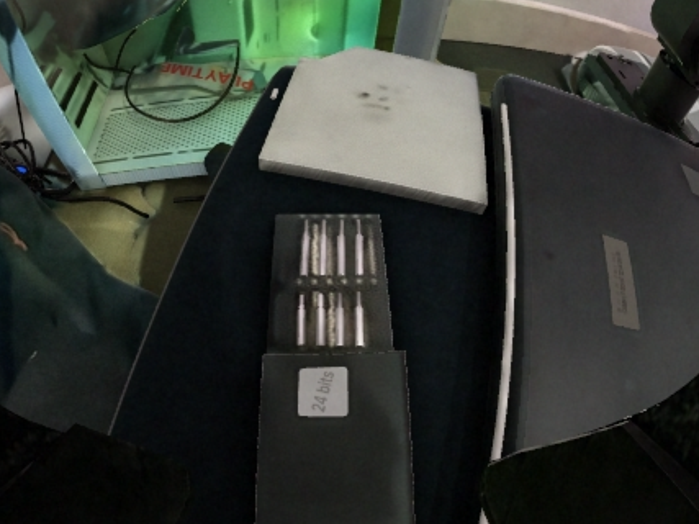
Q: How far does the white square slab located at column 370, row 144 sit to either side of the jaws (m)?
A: About 0.021 m to the right.
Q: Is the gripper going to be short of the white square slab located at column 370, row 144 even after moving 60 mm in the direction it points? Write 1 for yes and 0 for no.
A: 1
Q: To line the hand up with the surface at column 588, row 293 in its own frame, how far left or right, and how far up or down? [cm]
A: Aligning the claw with the surface at column 588, row 293 in gripper coordinates takes 11.3 cm to the right and 2.4 cm up.
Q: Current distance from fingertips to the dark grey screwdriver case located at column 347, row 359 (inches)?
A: That's about 2.4 in.
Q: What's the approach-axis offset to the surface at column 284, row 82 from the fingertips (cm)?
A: 18.7 cm or so.
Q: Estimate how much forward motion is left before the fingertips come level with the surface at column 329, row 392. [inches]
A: Approx. 2.1 in.
